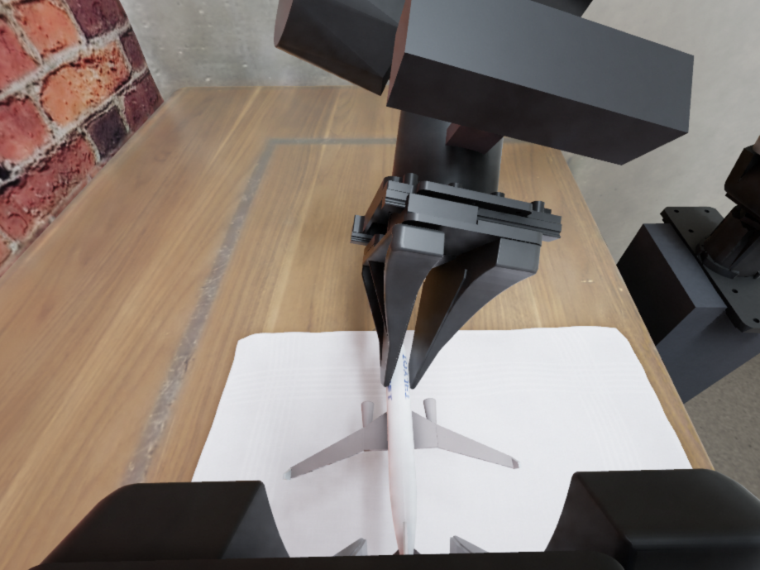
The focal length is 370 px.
Is the spot at (x=27, y=528) inside 6 in of the manipulator's finger tips? (Y/N) N
How far forward until the jaws are level with the spot at (x=414, y=427)? 3.3 in forward.
Where is the spot at (x=414, y=427) left-right relative to the gripper fingers, and how far? About 0.3 in to the right.
